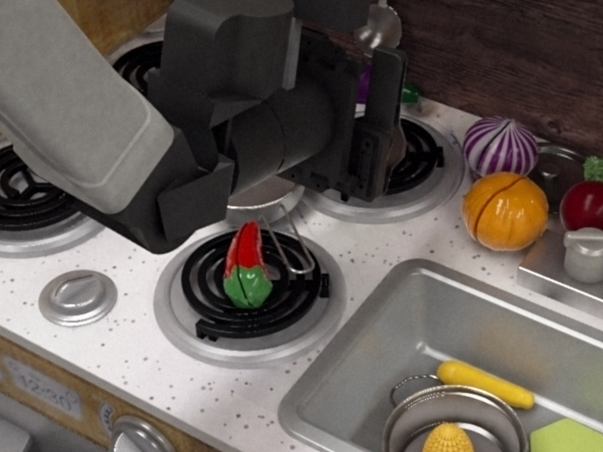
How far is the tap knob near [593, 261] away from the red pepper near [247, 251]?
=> 24.1 cm
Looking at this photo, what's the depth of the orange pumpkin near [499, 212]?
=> 85.3 cm
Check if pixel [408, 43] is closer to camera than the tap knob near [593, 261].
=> no
